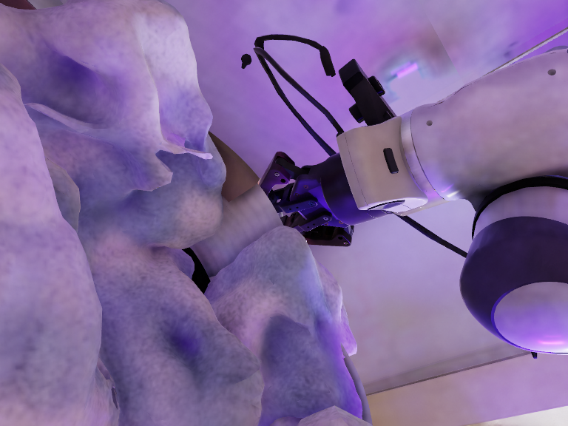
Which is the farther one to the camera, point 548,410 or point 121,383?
point 548,410

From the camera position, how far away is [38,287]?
7.35 inches

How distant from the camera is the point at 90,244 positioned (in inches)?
13.14

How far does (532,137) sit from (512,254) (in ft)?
0.28

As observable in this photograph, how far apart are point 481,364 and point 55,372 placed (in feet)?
4.16

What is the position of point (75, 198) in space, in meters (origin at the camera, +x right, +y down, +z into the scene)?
(-0.133, -0.009, 0.285)

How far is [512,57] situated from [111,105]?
1.54 meters

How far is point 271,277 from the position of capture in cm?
36.0

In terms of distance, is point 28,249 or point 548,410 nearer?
point 28,249

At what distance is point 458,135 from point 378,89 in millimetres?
130

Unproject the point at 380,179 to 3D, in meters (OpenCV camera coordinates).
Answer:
(0.074, -0.026, 0.345)

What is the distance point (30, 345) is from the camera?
0.611 ft

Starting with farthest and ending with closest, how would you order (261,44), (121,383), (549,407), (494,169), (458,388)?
(458,388)
(549,407)
(261,44)
(494,169)
(121,383)

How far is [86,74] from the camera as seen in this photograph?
11.90 inches

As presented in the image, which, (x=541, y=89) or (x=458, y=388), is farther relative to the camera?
(x=458, y=388)

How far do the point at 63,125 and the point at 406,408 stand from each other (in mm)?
1260

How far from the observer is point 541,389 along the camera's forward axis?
3.583 feet

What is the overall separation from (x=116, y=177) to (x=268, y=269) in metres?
0.14

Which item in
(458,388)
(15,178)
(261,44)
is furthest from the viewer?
(458,388)

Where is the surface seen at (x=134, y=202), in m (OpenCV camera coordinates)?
(-0.119, -0.009, 0.355)

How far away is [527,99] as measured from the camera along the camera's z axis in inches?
12.05

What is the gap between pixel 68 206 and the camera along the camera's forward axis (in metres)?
0.28

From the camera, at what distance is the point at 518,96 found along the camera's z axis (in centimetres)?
31.0
